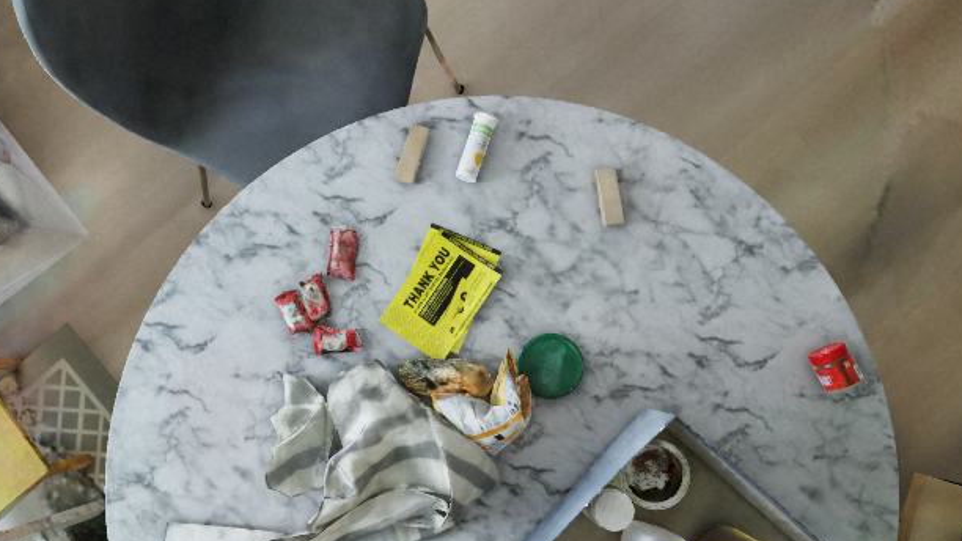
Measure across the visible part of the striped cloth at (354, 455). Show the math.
Physical size ≈ 27.0 cm
Endpoints: (270, 462), (480, 447)
Apparent size = √((480 - 270)² + (462 - 447)²) = 211 px
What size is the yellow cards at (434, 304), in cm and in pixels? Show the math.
Physical size ≈ 15.0 cm
Endpoints: (409, 342), (472, 250)
Apparent size = √((472 - 409)² + (342 - 250)²) = 112 px
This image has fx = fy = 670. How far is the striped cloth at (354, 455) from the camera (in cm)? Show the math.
Distance = focal length × physical size / apparent size = 670 × 27.0 / 211 = 85.7 cm
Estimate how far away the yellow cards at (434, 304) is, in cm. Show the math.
Distance = focal length × physical size / apparent size = 670 × 15.0 / 112 = 89.7 cm
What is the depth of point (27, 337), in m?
1.694
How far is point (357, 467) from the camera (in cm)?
83.2
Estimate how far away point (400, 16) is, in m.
1.212
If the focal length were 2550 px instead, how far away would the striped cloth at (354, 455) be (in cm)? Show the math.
Distance = focal length × physical size / apparent size = 2550 × 27.0 / 211 = 326.3 cm
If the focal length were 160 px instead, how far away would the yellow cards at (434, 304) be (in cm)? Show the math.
Distance = focal length × physical size / apparent size = 160 × 15.0 / 112 = 21.4 cm
